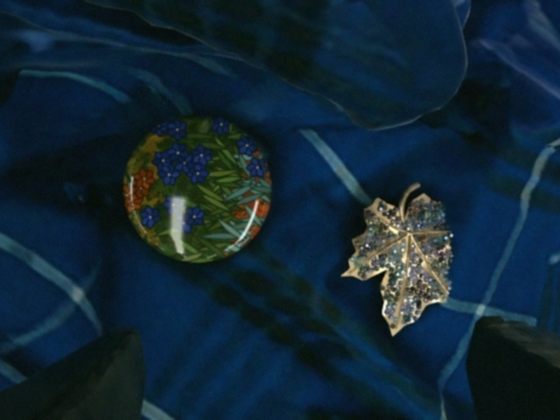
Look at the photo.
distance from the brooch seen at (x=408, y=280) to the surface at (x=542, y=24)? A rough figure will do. About 8 cm, straight-line.
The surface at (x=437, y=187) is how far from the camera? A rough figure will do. About 23 cm.
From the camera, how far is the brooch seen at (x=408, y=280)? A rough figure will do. I'd say 22 cm.
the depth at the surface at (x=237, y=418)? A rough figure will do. About 22 cm from the camera.
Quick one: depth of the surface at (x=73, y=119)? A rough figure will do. Around 22 cm.
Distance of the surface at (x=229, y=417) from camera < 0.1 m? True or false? false
